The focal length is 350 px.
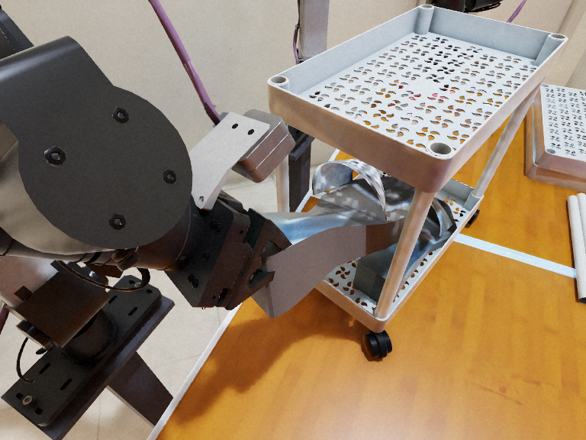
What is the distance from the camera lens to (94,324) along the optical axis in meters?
0.424

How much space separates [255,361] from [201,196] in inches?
13.15

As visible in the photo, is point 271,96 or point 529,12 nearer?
point 271,96

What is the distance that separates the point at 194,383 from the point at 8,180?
0.425 m

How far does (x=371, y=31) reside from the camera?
1.436 ft

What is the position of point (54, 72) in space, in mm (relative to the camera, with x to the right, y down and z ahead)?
(-74, -46, 109)

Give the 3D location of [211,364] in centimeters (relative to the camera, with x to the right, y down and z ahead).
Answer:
(-11.1, 19.8, 48.2)

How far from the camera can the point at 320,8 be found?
2.143 feet

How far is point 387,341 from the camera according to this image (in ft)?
1.543

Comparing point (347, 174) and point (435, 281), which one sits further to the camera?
point (435, 281)

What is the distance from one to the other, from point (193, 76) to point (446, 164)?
191mm

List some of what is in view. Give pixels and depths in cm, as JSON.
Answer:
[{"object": "perforated tray", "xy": [439, 24], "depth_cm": 50.3}]

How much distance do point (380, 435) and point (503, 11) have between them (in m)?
1.601

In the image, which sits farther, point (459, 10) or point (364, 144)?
point (459, 10)

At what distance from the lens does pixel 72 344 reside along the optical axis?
16.21 inches

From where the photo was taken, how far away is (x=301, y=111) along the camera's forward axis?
32.9 centimetres

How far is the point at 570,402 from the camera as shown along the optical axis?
0.447 m

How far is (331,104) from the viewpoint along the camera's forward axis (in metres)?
0.377
